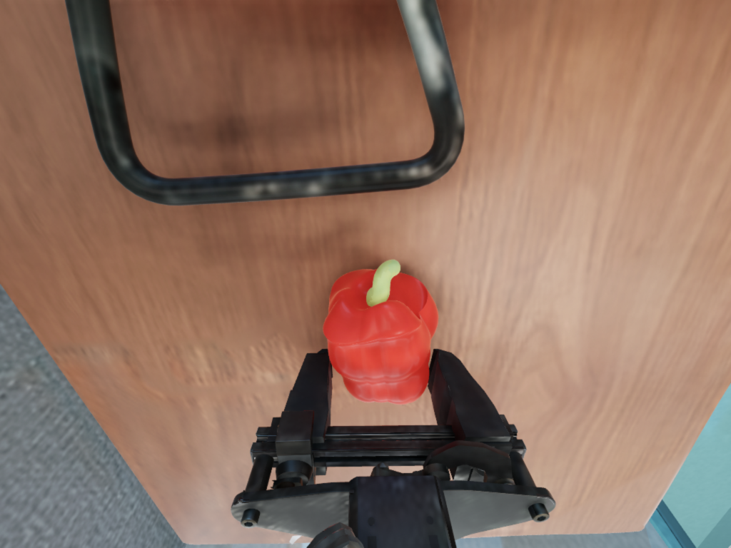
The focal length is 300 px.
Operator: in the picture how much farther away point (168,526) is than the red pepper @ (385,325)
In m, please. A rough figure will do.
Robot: 0.15 metres
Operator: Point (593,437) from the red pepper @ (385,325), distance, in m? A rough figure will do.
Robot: 0.20 metres
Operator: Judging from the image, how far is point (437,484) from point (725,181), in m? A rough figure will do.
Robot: 0.17 metres
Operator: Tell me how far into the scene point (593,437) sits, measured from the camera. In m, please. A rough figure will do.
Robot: 0.20 metres
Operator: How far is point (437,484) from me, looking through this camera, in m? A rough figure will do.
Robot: 0.09 metres
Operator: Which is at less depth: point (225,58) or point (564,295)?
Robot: point (225,58)
